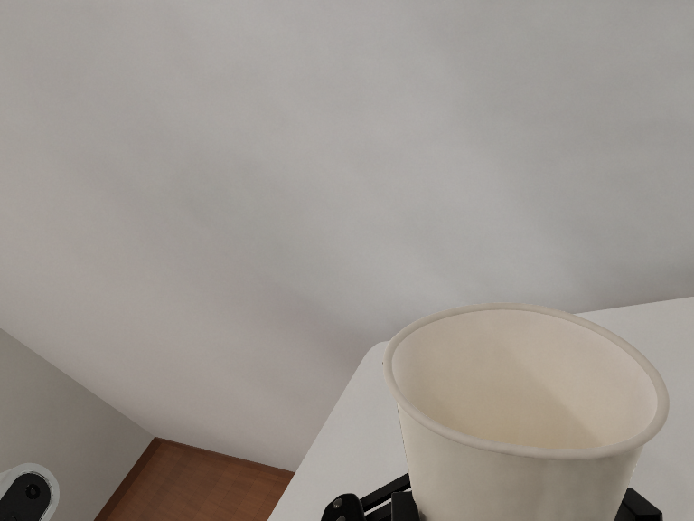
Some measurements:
the paper cup at [501, 398] camera range (cm) ... 20.6
pixel [253, 156] camera range (cm) ... 69.6
pixel [368, 12] camera range (cm) ... 45.3
pixel [267, 177] camera range (cm) ... 71.7
